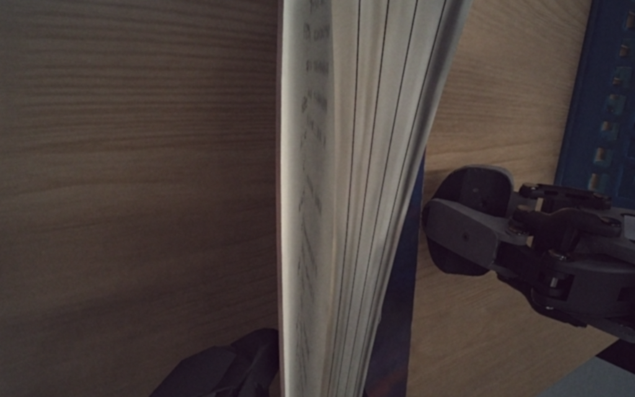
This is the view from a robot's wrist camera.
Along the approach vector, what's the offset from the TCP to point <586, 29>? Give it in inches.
10.0 inches

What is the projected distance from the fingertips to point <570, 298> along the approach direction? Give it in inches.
2.0 inches

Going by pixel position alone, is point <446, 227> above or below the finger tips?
above

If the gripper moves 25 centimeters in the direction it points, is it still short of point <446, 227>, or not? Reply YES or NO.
NO

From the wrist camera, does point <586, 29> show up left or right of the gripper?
right

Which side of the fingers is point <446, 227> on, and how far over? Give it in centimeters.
6.8 centimeters to the right

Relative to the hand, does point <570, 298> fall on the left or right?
right

